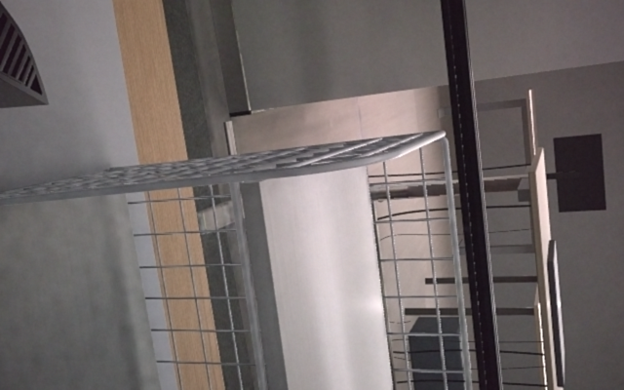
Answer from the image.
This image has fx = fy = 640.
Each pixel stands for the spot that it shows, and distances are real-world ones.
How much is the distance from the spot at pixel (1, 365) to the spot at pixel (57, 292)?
5.6cm
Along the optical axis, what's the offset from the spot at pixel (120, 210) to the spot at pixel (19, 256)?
-8.5cm
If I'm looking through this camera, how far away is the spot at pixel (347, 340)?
35.0cm
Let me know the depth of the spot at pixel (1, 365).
36.0cm
